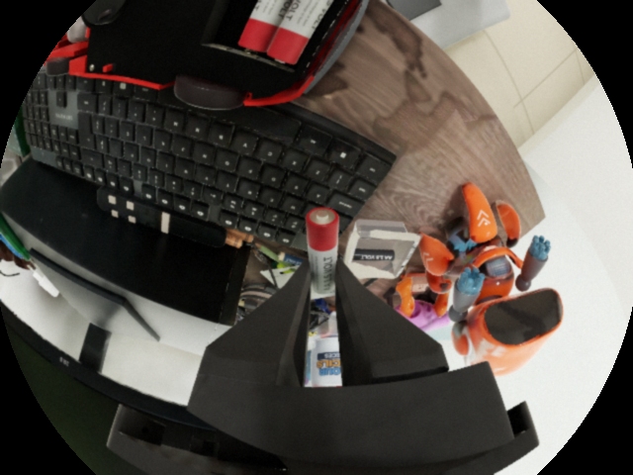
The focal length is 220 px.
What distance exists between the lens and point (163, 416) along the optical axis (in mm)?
141

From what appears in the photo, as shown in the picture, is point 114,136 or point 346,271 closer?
point 346,271

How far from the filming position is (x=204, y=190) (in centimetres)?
16.7

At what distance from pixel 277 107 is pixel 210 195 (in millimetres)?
92

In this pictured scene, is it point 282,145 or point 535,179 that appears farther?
point 535,179

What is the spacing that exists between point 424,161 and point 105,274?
0.992 ft

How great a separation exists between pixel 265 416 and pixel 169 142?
17.8cm

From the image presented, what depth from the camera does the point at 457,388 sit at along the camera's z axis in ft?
0.108

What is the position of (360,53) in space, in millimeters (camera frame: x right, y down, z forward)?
(29, -119, 109)

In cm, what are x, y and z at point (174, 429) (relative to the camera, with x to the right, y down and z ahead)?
(-15.0, 20.4, 13.8)

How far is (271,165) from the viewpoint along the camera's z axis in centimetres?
15.6

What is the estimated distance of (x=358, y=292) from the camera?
74 millimetres

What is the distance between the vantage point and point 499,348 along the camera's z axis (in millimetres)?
102

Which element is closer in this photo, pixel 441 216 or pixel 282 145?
pixel 282 145

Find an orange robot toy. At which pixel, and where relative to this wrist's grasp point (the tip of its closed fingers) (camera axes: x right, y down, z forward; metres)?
[535,316], offset (0.155, 0.041, -0.019)

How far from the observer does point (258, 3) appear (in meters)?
0.052

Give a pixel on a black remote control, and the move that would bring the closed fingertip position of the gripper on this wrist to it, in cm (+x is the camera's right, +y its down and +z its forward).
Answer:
(141, 208), offset (-17.0, -4.4, 4.8)

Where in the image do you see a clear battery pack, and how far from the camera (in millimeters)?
(403, 254), 226 millimeters

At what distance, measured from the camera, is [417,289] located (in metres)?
0.295

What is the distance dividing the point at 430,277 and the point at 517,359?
14.3cm
